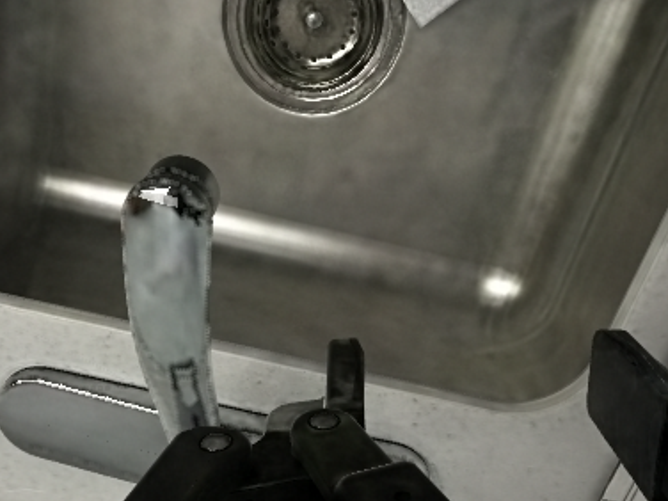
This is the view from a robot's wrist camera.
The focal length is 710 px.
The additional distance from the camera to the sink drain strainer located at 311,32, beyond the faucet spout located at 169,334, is 281 mm.
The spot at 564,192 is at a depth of 487 mm.
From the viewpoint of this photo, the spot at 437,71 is 473 mm away.
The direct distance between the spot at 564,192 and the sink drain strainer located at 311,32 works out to 201 mm.
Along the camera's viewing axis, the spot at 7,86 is 465 mm out.
